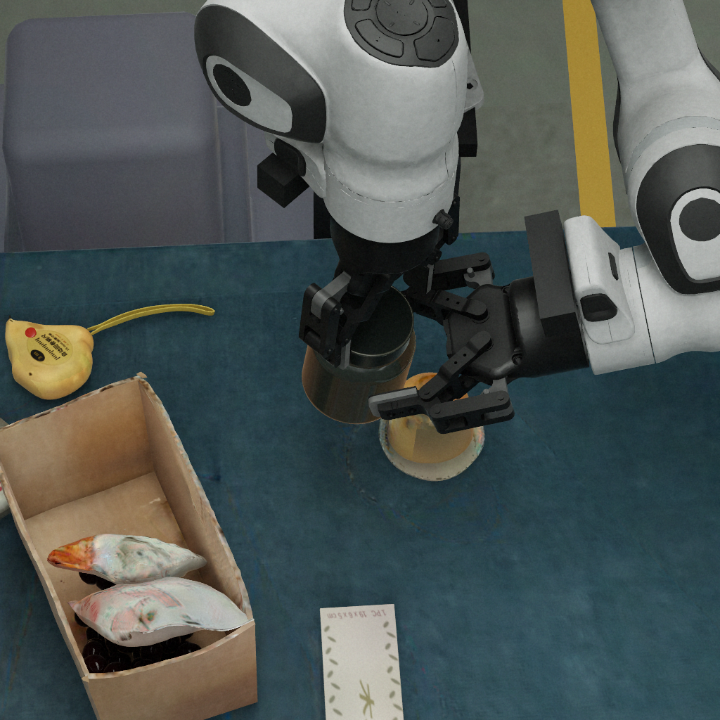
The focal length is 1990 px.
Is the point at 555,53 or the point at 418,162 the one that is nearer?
the point at 418,162

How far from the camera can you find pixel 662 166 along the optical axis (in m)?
1.374

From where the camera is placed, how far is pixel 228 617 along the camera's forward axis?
4.801 feet

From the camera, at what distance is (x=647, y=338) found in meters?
1.436

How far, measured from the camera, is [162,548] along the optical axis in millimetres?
1546

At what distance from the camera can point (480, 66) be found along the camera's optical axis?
9.657 ft

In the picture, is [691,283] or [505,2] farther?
[505,2]

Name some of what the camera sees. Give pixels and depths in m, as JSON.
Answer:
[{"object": "yellow tape measure", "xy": [52, 347], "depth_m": 1.724}]

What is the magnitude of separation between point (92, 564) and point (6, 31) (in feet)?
5.281

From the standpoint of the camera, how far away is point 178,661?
143.8cm

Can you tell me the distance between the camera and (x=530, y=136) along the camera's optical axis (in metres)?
2.874

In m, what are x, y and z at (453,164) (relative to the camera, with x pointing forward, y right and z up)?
(1.276, 0.060, 0.125)

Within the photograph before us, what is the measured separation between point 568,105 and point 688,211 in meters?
1.558

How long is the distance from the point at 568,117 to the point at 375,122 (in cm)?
173.0

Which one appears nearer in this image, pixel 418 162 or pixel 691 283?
pixel 418 162

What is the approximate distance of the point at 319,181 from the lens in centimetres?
130.0

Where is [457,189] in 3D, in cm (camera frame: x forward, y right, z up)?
(192.2, 9.4, 16.5)

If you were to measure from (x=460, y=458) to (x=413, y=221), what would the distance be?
46.0cm
